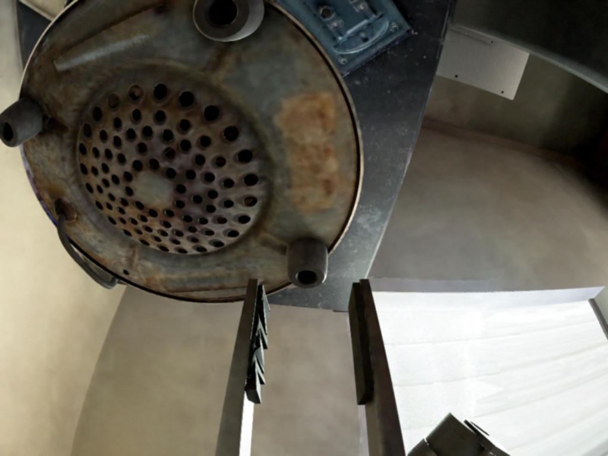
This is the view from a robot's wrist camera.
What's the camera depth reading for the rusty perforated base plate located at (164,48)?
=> Approx. 3.6 inches
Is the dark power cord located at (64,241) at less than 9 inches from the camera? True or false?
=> True
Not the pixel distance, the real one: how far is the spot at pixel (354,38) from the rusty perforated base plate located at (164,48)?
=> Approx. 7.2 inches
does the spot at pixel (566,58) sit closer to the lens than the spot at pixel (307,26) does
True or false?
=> False
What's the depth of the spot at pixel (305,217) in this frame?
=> Approx. 5.6 inches
